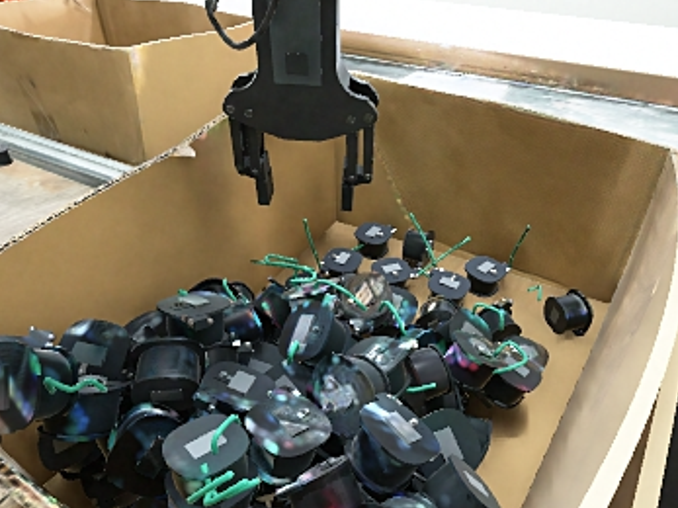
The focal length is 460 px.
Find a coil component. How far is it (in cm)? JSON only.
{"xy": [16, 380], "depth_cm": 17.2}
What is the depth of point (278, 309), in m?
0.301
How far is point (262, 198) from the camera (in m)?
0.317
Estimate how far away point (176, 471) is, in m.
0.170
